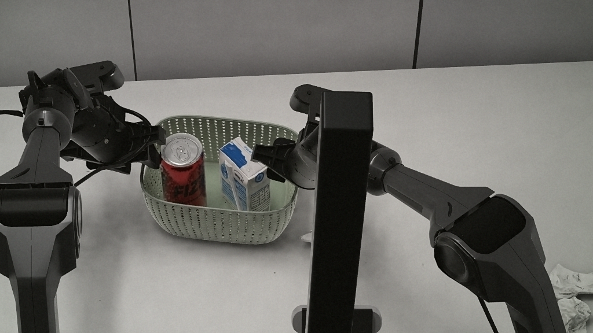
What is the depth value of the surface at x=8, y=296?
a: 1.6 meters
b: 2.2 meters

b

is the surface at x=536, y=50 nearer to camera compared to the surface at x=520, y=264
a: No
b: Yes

a

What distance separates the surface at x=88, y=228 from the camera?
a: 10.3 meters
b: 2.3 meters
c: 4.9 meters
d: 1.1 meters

b

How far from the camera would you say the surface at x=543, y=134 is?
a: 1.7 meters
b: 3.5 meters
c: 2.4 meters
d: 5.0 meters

c

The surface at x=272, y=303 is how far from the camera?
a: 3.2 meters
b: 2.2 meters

b

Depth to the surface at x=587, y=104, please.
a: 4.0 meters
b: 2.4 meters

b

